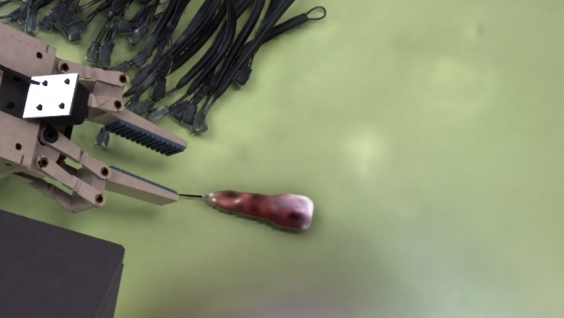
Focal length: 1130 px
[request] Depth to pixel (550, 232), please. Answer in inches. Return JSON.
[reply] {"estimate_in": 32.9}
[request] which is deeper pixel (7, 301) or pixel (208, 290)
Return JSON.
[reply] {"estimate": "pixel (208, 290)"}
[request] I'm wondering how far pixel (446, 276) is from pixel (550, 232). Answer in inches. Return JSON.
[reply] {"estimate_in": 3.4}
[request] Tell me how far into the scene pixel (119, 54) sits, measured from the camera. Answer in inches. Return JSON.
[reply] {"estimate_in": 33.6}
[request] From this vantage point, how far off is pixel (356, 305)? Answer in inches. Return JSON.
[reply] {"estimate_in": 31.7}
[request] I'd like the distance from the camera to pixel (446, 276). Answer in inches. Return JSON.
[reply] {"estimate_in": 32.2}
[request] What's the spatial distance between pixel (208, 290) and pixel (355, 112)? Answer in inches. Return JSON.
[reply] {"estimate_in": 6.9}
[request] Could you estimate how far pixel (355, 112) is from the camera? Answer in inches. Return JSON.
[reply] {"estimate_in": 33.7}
